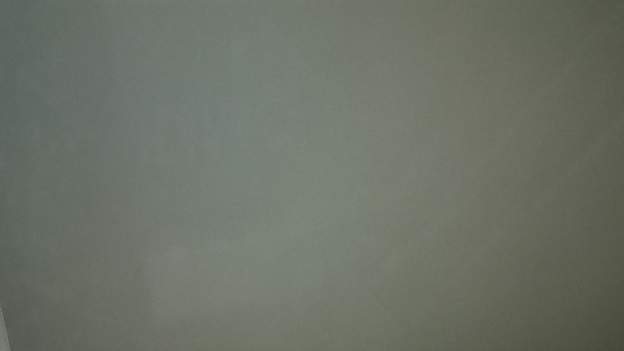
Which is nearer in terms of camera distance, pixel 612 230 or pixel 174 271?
pixel 174 271

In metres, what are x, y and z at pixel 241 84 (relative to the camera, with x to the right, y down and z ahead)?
(-0.013, -0.017, 0.263)

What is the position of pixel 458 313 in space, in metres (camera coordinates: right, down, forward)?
(0.031, 0.029, 0.296)

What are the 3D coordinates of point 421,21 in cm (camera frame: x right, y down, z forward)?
(2.1, -3.0, 26.7)

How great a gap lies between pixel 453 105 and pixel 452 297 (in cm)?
4.4

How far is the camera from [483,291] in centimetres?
29.5

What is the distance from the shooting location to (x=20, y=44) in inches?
9.84

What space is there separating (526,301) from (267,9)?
8.9 centimetres

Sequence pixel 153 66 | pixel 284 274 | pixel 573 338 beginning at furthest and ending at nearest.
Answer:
pixel 573 338 → pixel 284 274 → pixel 153 66

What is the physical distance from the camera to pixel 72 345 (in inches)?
10.90

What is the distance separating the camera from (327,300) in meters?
0.287

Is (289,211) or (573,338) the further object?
(573,338)

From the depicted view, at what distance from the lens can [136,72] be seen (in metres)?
0.257

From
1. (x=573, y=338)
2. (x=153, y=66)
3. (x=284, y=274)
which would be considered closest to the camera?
(x=153, y=66)

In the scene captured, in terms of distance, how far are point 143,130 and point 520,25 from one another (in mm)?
76

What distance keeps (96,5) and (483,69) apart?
0.254 feet

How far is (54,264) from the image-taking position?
0.882 feet

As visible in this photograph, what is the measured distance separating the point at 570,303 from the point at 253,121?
0.085 m

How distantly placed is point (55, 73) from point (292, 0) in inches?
1.81

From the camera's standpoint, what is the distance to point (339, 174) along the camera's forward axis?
27.6cm

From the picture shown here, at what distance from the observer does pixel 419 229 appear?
0.937ft

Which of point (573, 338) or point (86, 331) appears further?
point (573, 338)

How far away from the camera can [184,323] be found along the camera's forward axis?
0.281 meters
